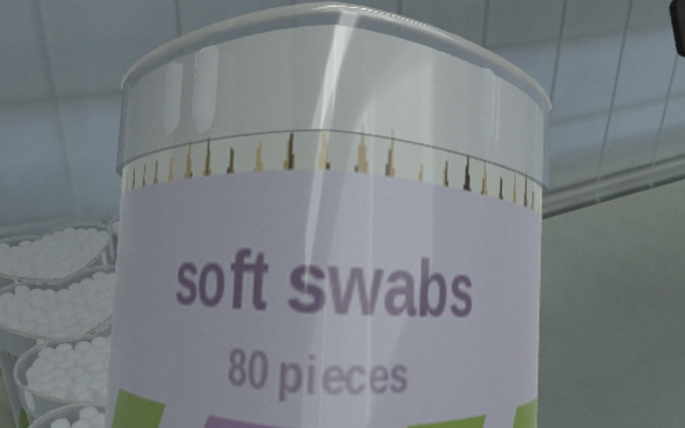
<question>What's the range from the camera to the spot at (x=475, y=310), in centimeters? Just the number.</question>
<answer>7.8</answer>
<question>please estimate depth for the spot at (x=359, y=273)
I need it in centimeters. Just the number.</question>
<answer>6.8</answer>
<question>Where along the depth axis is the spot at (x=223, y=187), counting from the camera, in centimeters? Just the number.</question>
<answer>7.4</answer>
